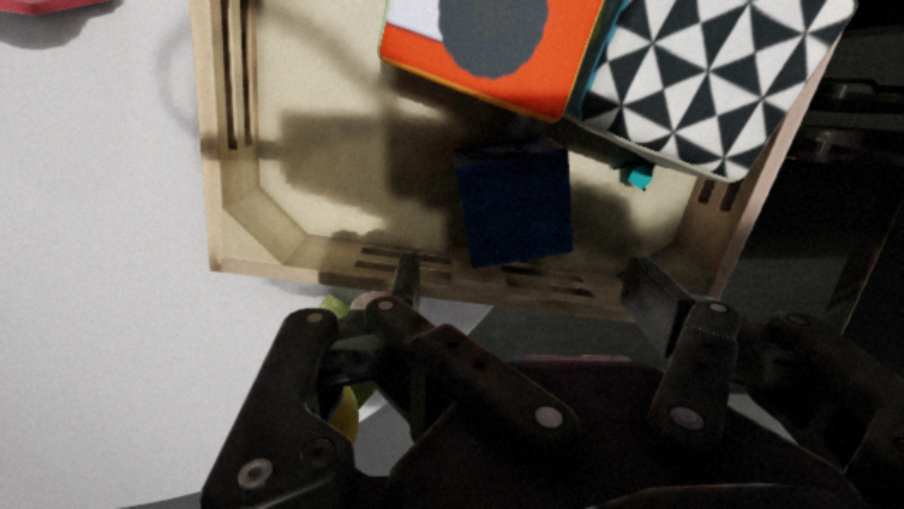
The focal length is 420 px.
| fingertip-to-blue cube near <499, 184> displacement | left 3 millimetres / up 22 millimetres / forward 45 millimetres |
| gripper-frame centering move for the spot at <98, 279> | left 263 millimetres / down 56 millimetres |
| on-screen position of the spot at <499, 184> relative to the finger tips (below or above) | above |
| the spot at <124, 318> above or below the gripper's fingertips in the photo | below |
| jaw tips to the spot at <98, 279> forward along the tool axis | 97 millimetres |
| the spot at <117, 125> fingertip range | 245 millimetres |
